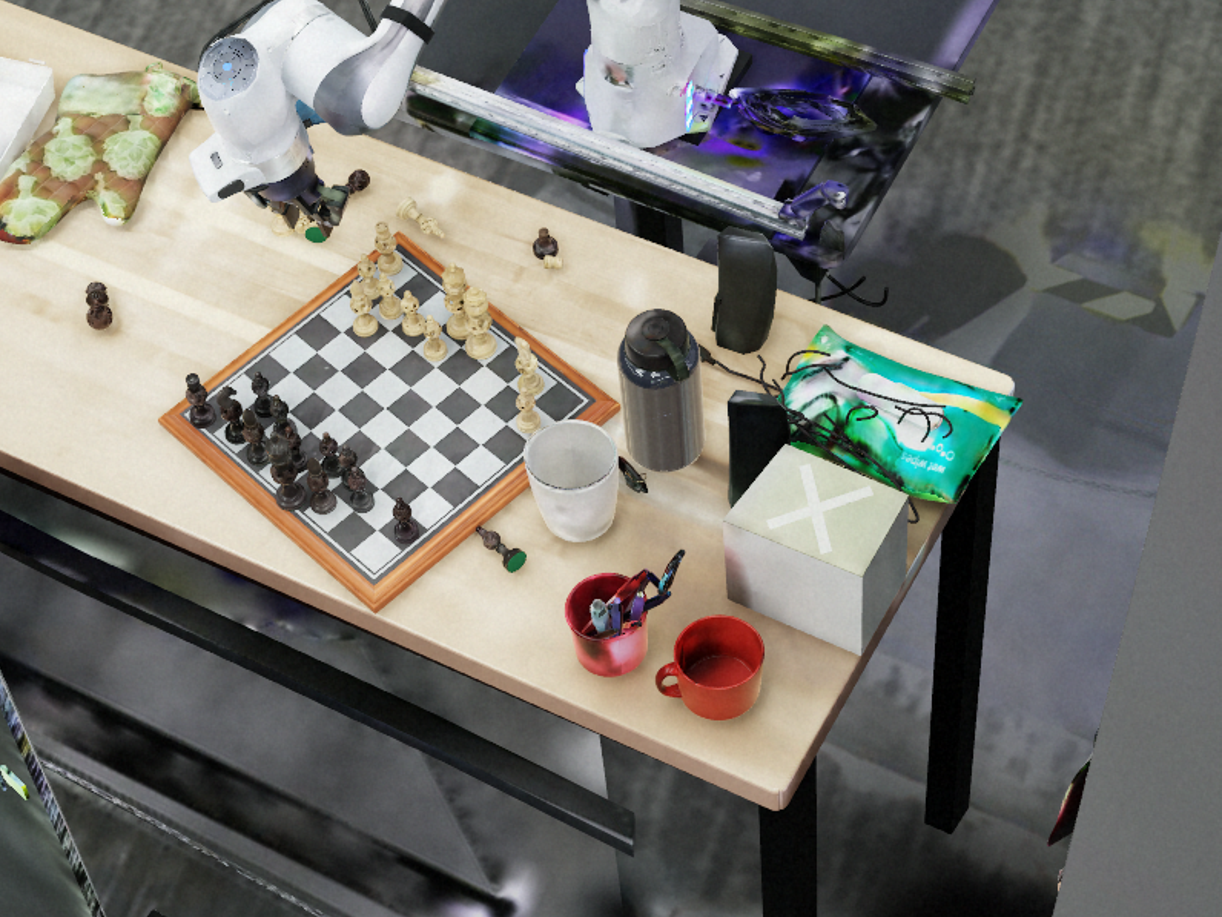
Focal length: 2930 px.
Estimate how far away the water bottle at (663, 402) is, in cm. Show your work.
Actual span ≈ 8.9 cm
Edge pixels: (621, 407), (702, 399)
Span in pixels = √((702 - 621)² + (407 - 399)²) = 81 px
Depth = focal length × actual span / span in pixels = 2930 × 8.9 / 81 = 321.9 cm
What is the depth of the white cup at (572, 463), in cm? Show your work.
Actual span ≈ 13.7 cm
Edge pixels: (562, 420), (591, 539)
Span in pixels = √((591 - 562)² + (539 - 420)²) = 122 px
Depth = focal length × actual span / span in pixels = 2930 × 13.7 / 122 = 329.0 cm
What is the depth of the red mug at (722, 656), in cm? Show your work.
Actual span ≈ 10.9 cm
Edge pixels: (692, 710), (744, 621)
Span in pixels = √((744 - 692)² + (710 - 621)²) = 103 px
Depth = focal length × actual span / span in pixels = 2930 × 10.9 / 103 = 310.1 cm
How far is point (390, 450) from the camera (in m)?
3.311
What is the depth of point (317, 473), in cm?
321.8
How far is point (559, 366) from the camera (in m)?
3.351
